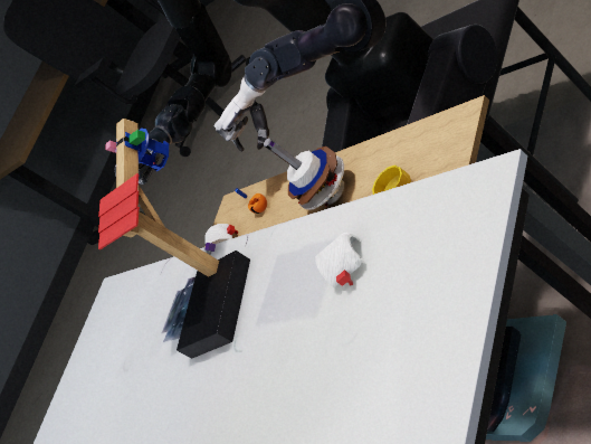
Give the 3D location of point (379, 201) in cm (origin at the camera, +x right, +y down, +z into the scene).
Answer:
(14.4, -3.4, 136.8)

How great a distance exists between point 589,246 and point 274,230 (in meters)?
0.600

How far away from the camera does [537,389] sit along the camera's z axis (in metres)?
1.808

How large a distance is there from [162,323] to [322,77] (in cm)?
206.8

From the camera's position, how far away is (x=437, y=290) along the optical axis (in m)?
1.143

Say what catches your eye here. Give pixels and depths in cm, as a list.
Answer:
- white faceted ring [306,171]: 158.6 cm
- stand [213,287]: 156.5 cm

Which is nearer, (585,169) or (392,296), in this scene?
(392,296)

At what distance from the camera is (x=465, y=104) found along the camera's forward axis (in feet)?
4.872

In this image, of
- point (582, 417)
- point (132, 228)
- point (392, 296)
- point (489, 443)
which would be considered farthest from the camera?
point (489, 443)

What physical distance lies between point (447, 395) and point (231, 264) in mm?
640

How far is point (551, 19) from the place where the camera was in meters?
2.555

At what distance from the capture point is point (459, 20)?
81.83 inches

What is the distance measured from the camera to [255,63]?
165.3 cm

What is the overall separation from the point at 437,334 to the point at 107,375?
3.228 feet

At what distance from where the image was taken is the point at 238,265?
5.142 feet

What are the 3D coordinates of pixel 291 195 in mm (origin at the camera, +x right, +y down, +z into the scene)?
(-9, -55, 1645)

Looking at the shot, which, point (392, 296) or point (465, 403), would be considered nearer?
point (465, 403)

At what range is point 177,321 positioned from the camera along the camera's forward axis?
1702 millimetres
